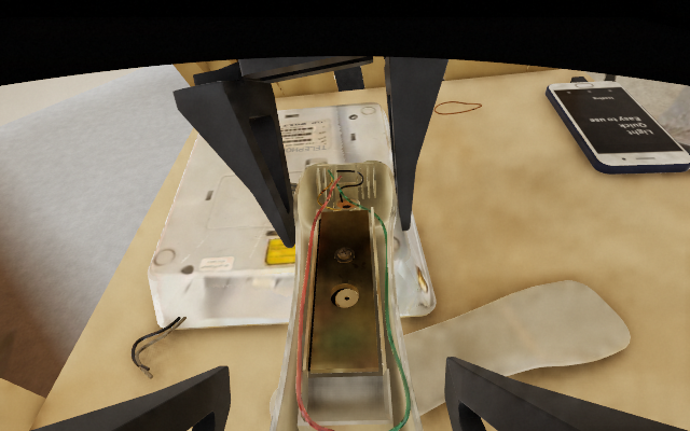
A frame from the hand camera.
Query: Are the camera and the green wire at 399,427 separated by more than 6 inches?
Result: no
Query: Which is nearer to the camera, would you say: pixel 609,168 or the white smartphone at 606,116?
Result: pixel 609,168
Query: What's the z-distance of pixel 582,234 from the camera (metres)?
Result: around 0.276 metres
